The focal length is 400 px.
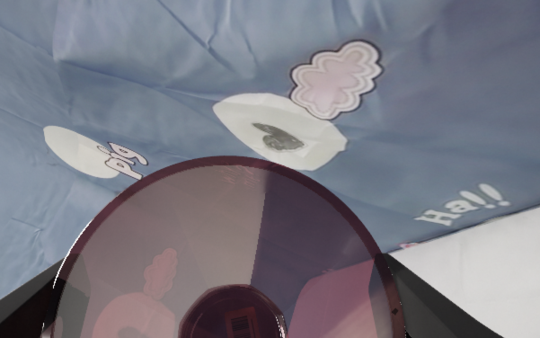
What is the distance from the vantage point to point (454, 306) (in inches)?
3.08

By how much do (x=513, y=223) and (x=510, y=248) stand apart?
0.027 meters

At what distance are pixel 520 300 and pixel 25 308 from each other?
39.9cm

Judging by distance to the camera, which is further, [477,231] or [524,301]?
[477,231]

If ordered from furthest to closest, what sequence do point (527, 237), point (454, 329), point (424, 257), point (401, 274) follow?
1. point (424, 257)
2. point (527, 237)
3. point (401, 274)
4. point (454, 329)

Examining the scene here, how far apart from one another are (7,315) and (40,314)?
1.0 centimetres

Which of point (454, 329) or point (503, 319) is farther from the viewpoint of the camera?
point (503, 319)

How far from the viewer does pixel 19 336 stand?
7.3 centimetres

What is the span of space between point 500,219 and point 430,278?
10.3 centimetres

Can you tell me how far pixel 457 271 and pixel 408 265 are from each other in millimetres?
84

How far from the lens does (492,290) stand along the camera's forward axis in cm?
39.2

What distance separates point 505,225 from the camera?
415 mm

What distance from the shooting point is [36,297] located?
7.8cm

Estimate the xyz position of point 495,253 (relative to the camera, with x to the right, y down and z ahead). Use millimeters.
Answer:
(221, 82, 410)

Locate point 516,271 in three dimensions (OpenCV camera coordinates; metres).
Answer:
(0.222, 0.092, 0.380)

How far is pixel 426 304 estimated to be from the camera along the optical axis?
0.259 feet

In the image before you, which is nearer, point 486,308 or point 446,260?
point 486,308

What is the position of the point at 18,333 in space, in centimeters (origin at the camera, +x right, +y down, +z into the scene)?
(-4.7, 3.1, 7.3)

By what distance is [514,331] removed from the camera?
354 millimetres

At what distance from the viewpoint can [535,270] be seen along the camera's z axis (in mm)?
364

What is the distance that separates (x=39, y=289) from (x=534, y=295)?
1.286ft

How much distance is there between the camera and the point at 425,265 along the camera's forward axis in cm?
49.2

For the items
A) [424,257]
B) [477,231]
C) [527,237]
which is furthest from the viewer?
[424,257]
